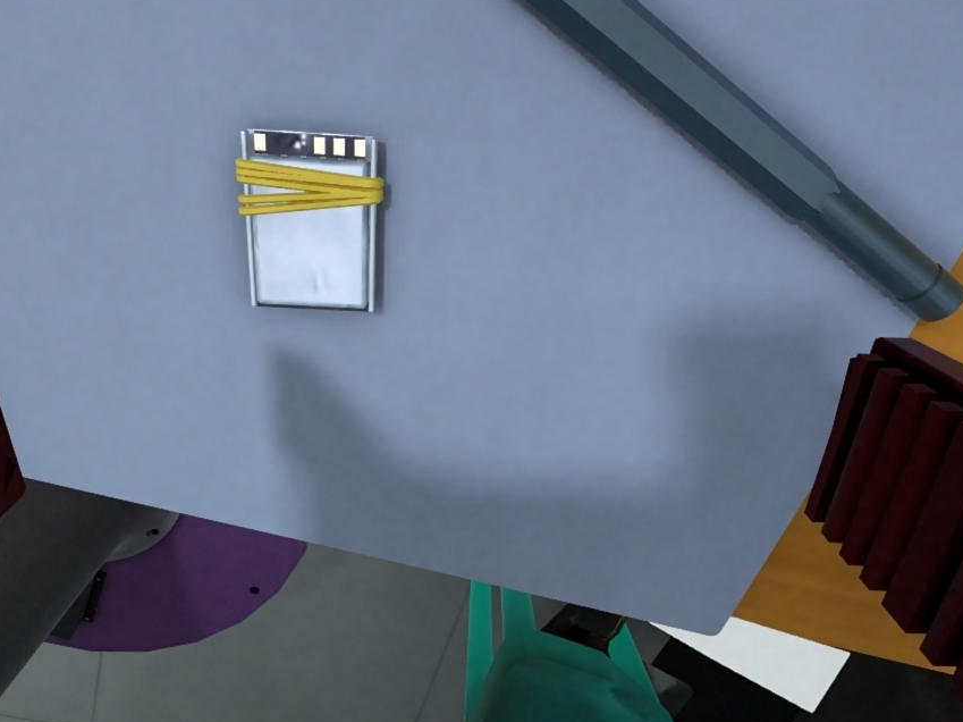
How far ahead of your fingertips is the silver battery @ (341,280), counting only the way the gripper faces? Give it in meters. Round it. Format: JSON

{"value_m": 0.06}

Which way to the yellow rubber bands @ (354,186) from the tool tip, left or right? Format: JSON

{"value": "left"}

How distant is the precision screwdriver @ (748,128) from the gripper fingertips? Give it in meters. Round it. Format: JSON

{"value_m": 0.08}

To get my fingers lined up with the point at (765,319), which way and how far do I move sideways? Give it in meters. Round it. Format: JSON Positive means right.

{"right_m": 0.07}

